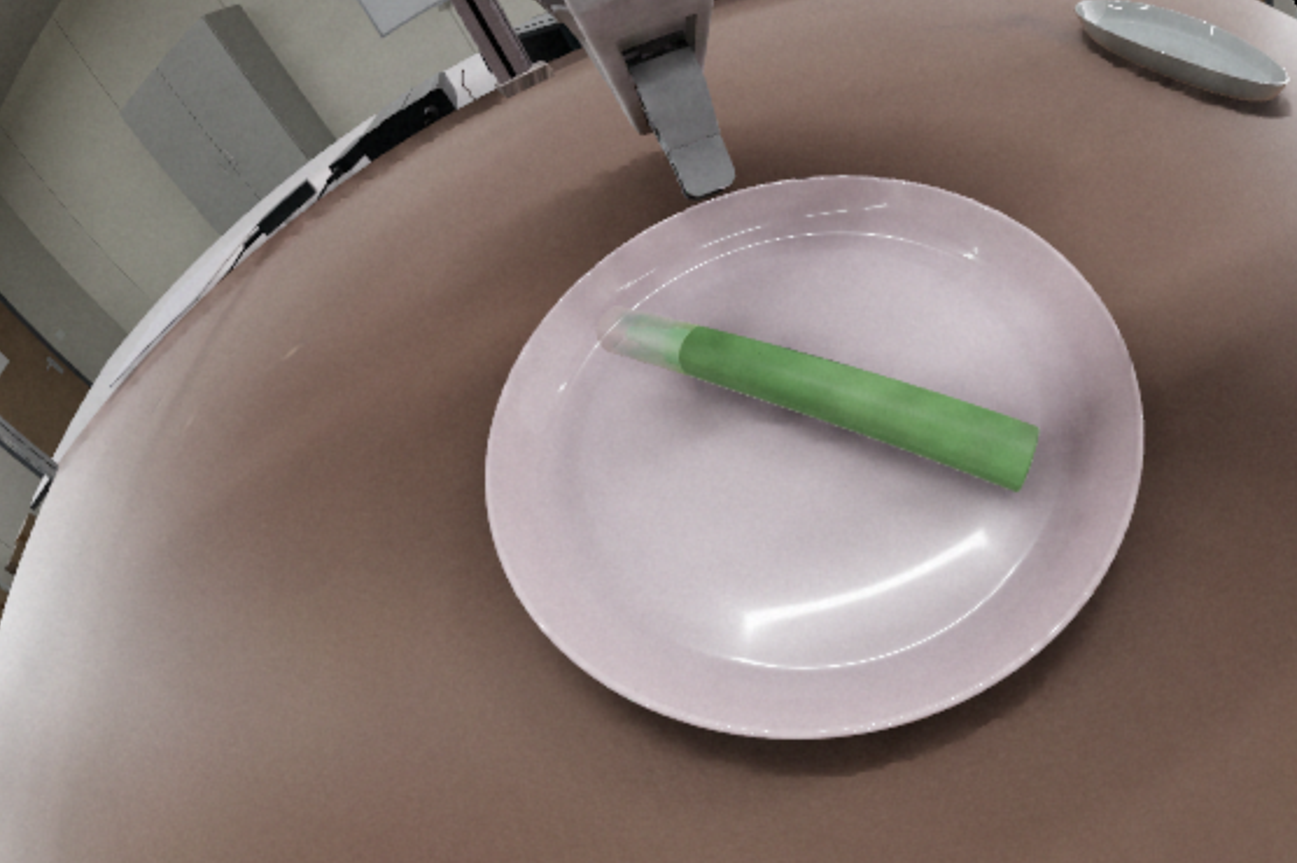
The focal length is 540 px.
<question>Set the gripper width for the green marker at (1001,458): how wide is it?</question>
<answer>1.6 centimeters</answer>
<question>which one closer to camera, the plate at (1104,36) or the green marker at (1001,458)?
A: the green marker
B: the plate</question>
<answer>A</answer>
